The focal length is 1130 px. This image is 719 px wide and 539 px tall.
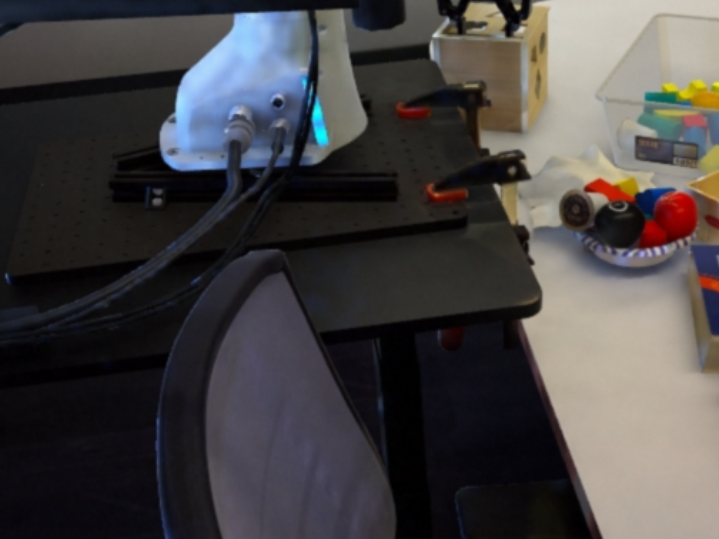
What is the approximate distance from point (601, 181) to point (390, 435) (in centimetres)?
41.3

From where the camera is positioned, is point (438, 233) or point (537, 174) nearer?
point (438, 233)

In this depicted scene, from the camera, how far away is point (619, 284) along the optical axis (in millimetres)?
1292

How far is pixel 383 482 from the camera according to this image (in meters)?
1.07

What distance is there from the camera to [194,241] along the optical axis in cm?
104.4

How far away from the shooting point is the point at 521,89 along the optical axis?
5.297 feet

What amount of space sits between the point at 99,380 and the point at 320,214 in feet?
4.82

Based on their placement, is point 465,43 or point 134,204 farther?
point 465,43

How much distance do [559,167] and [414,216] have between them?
40.2cm

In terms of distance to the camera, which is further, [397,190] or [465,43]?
[465,43]

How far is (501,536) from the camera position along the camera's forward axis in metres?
1.14

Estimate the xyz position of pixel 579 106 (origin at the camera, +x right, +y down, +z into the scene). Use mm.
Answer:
(338, -250, 1718)

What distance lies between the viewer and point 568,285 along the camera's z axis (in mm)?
1299

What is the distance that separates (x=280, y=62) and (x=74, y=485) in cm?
132.8

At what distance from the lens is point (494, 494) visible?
1.20m

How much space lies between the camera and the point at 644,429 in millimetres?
1075

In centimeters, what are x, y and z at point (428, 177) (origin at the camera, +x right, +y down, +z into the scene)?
(7.4, -9.9, 120.9)
